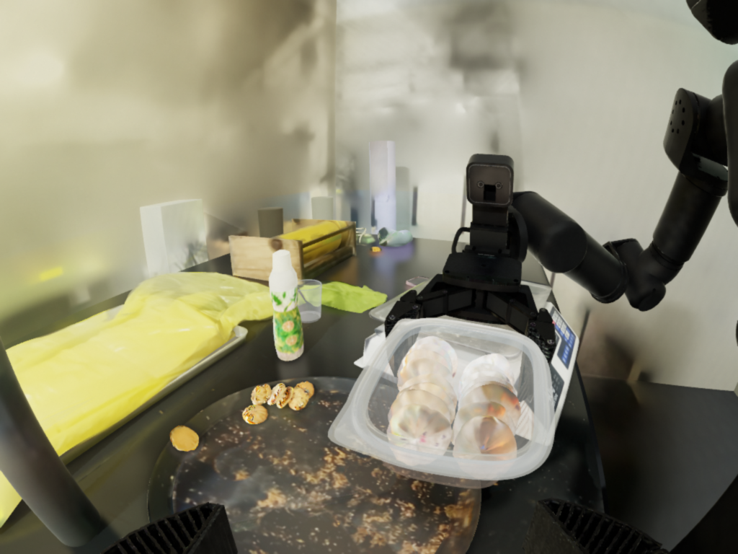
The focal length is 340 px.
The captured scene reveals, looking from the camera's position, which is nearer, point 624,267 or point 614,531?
point 614,531

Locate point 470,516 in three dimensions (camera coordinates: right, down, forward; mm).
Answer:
(108, 256, 285)

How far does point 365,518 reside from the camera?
299mm

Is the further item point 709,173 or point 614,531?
point 709,173

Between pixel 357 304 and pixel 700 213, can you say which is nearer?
pixel 700 213

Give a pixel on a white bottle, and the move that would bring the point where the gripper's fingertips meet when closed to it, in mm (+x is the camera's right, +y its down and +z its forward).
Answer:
(284, 347), offset (-160, 41, 483)

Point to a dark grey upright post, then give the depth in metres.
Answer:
[76, 515], 0.192 metres

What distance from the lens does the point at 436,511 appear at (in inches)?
12.01

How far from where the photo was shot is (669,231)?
1.246 feet

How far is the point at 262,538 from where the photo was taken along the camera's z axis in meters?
0.264

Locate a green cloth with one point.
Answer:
[364, 295]

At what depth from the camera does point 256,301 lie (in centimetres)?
82.8

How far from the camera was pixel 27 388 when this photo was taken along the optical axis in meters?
0.338

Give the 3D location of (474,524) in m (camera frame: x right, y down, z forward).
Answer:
(0.109, 0.256, 0.271)

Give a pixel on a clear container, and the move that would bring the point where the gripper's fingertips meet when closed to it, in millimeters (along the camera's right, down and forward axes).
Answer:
[418, 393], offset (25, -18, 80)

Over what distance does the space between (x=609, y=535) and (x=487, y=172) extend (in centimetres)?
30.3

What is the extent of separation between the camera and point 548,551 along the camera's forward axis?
0.236ft

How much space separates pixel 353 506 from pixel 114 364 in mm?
482

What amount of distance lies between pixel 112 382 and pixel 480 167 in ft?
2.017

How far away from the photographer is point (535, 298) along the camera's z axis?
2.038ft

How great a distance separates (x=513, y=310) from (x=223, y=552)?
0.292 m
